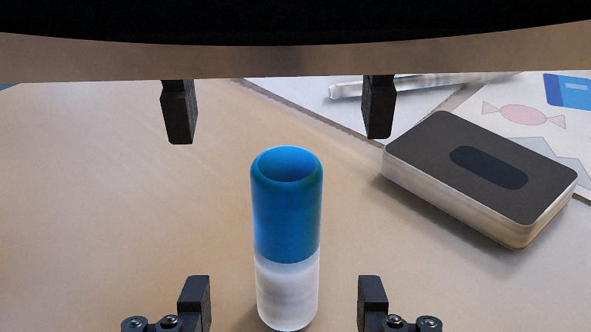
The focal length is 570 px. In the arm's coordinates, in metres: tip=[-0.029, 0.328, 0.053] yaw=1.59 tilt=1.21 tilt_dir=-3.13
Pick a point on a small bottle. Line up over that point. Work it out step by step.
Small bottle: at (298, 303)
Going straight down, the gripper lands: below the picture
Gap right in the picture ≈ 0.005 m
Gap up in the picture ≈ 0.024 m
Picture right, in the arm's axes = (cos(yaw), sin(yaw)) = (cos(1.59), sin(1.59)) = (-0.019, 1.000)
Picture up, in the arm's axes = (-sin(yaw), cos(yaw)) = (-1.000, -0.019)
Move = gap right * picture right + gap up * picture up = 0.005 * (-0.019, 1.000) + 0.024 * (-1.000, -0.019) = (-0.024, 0.005) m
New position = tip + move = (-0.029, 0.328) + (-0.024, 0.005) = (-0.053, 0.333) m
Length of the move = sqrt((-0.024)^2 + 0.005^2) = 0.025 m
Lined up before the move (within 0.02 m)? 0.025 >= 0.02, so no
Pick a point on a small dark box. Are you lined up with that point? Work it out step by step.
Small dark box: at (489, 198)
Going straight down, the gripper lands: below the picture
Gap right in the picture ≈ 0.100 m
Gap up in the picture ≈ 0.088 m
Picture right, in the arm's axes = (cos(yaw), sin(yaw)) = (cos(1.59), sin(1.59)) = (-0.019, 1.000)
Picture up, in the arm's axes = (-sin(yaw), cos(yaw)) = (-1.000, -0.019)
Move = gap right * picture right + gap up * picture up = 0.100 * (-0.019, 1.000) + 0.088 * (-1.000, -0.019) = (-0.090, 0.098) m
New position = tip + move = (-0.029, 0.328) + (-0.090, 0.098) = (-0.119, 0.426) m
Length of the move = sqrt((-0.090)^2 + 0.098^2) = 0.133 m
Lined up (within 0.02 m)? 0.133 >= 0.02, so no
